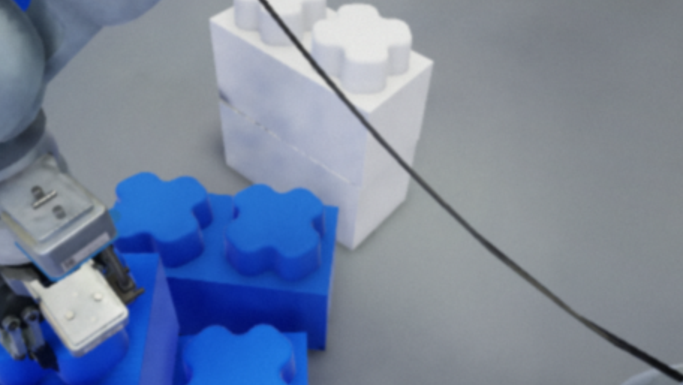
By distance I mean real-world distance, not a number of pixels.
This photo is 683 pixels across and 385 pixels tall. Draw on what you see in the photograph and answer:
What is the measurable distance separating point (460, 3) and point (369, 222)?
789 mm

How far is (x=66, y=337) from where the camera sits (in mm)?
387

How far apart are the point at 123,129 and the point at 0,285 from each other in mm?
812

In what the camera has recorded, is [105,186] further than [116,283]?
Yes

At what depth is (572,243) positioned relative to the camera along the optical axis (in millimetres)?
1050

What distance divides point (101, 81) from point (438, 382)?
0.896 m

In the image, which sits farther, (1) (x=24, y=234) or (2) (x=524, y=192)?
(2) (x=524, y=192)

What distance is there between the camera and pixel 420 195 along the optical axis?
1.104 meters

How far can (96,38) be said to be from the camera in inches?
53.79

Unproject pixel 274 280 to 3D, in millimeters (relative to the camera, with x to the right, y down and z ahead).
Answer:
(-85, 113, 786)

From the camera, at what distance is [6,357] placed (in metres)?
0.483

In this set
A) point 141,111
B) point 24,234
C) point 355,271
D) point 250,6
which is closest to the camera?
point 24,234

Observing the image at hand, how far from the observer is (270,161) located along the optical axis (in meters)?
1.022

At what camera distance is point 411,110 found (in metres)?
0.897

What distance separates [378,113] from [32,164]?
0.530 m

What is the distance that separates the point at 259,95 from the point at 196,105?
343mm

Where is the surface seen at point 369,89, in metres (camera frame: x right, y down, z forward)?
(0.036, -0.136, 0.812)

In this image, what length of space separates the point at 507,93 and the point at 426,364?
2.182 feet

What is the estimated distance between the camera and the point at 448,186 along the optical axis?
112.2cm

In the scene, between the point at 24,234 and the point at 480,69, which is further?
the point at 480,69

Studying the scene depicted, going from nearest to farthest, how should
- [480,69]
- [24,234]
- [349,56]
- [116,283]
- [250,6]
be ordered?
1. [24,234]
2. [116,283]
3. [349,56]
4. [250,6]
5. [480,69]

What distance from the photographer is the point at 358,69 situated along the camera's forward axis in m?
0.788

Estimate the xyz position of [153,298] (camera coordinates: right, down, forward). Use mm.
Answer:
(-179, 101, 587)
